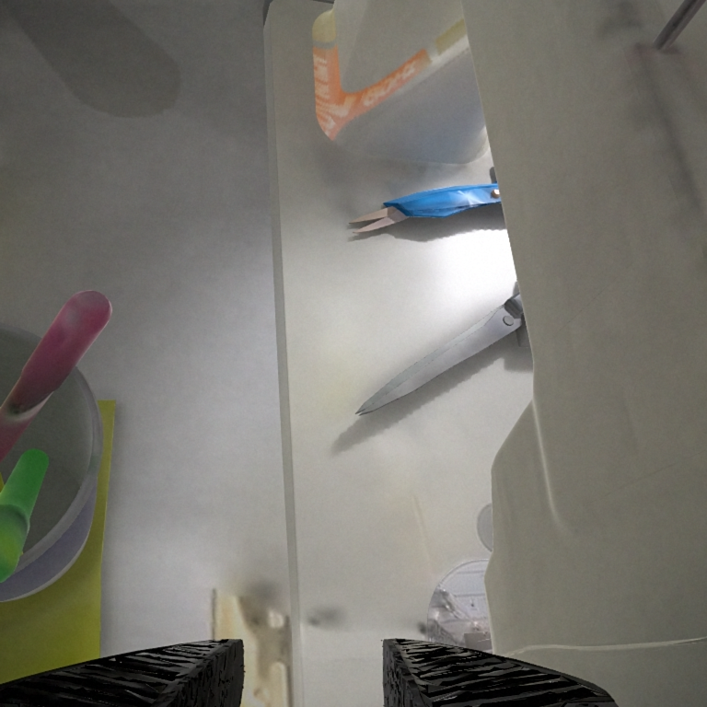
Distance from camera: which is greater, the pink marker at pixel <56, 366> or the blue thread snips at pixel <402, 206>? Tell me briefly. The blue thread snips, by depth.
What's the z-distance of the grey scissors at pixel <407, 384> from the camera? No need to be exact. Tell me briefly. 14 inches from the camera.
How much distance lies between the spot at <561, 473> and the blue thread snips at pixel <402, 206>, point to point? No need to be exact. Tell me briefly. Estimated: 10 inches.
